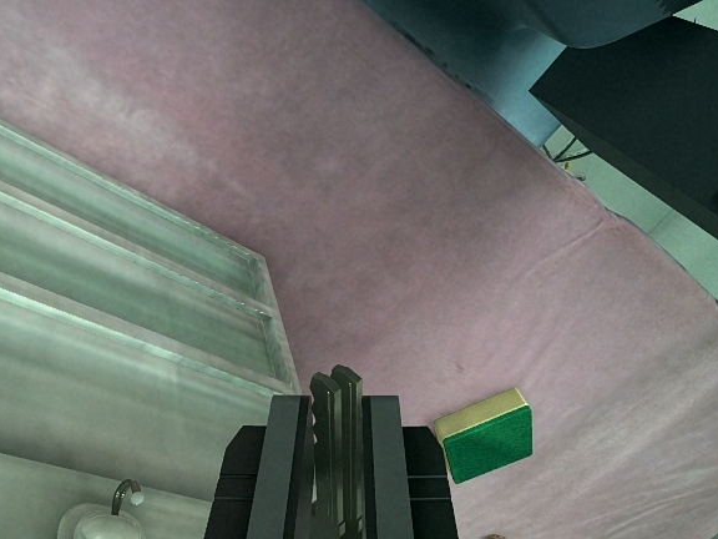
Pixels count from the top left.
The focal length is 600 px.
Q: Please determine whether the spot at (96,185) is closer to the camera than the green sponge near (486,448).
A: yep
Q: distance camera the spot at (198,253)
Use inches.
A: approx. 13.5 inches
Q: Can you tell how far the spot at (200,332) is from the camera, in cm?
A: approx. 28.3 centimeters
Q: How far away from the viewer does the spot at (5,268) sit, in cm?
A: approx. 22.8 centimeters
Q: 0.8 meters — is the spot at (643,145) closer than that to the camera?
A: yep
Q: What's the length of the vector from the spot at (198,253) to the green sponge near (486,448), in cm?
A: approx. 32.6 centimeters
